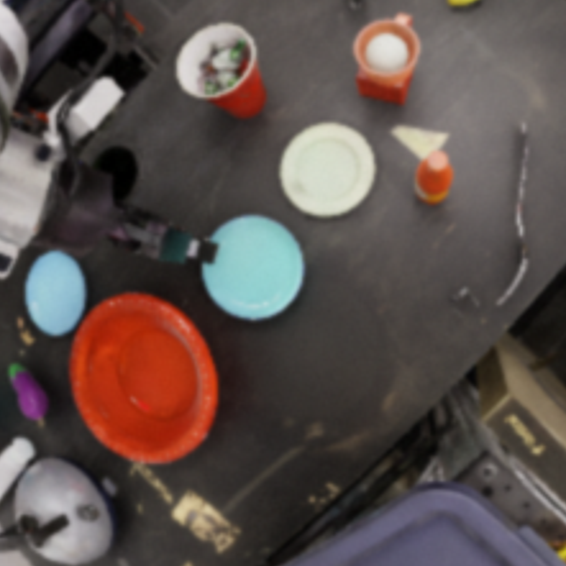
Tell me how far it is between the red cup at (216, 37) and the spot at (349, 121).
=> 6.5 inches
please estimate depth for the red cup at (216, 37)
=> 17.5 inches
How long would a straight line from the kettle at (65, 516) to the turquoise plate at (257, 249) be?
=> 14.9 inches
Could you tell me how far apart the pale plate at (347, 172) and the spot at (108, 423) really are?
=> 14.7 inches
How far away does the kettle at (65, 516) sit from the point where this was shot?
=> 19.5 inches
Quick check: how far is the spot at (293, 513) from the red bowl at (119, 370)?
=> 9.8 inches
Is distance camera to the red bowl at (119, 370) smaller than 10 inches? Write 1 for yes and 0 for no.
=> 0
